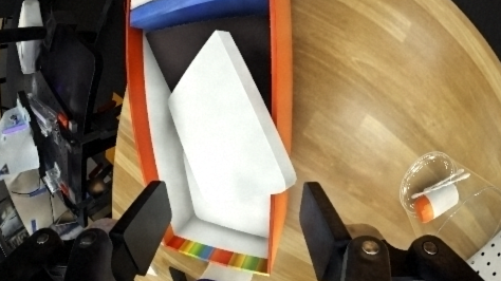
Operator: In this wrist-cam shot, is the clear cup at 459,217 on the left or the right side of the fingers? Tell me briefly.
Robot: Right, judging by the image.
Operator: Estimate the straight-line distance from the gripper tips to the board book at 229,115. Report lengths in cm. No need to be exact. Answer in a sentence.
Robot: That's about 4 centimeters.
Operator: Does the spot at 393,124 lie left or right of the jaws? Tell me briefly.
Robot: Looks like right.
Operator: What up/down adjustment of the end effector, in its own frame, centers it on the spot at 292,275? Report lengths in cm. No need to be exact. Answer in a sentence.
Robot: Shift 22 centimeters down.
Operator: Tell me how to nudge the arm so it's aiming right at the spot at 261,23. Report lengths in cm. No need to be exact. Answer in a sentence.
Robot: You'd go 2 centimeters right and 9 centimeters up.
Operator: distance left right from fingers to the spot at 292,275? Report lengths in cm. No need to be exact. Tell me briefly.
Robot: 7 centimeters right, approximately.
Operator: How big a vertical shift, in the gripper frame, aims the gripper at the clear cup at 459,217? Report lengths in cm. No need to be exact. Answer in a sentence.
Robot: Jog 6 centimeters down.
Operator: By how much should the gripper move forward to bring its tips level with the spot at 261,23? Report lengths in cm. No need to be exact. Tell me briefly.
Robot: About 6 centimeters.
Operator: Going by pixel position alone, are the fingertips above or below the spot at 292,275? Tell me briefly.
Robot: The fingertips appear above the spot at 292,275 in the frame.
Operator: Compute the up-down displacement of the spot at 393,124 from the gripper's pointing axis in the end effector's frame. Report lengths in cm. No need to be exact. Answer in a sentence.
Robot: Moving 2 centimeters up aligns it.
